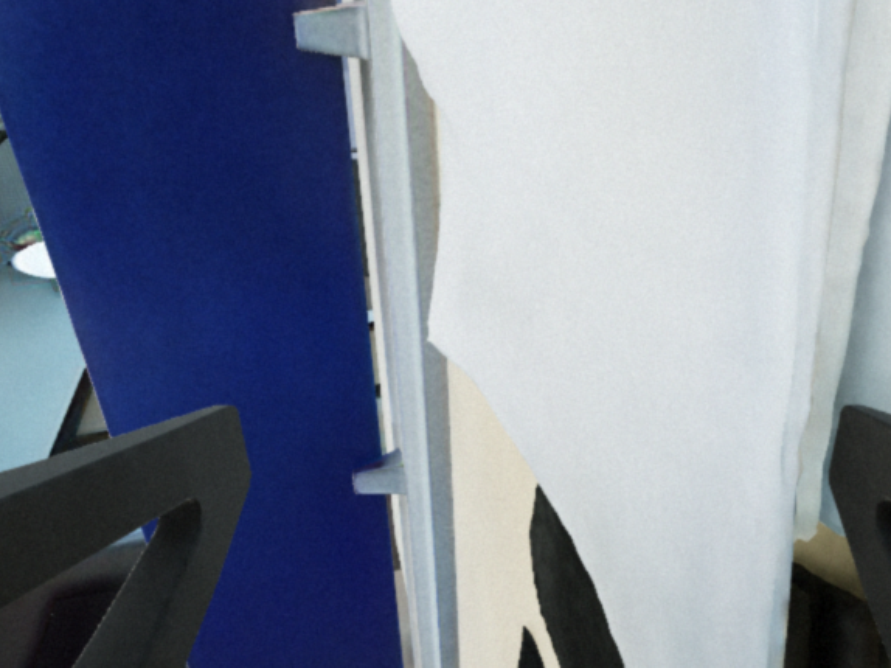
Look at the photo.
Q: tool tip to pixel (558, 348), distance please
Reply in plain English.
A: 3.8 cm, roughly.
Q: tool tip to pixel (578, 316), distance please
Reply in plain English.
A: 3.0 cm, roughly.
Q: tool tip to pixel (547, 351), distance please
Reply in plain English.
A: 4.4 cm, roughly.
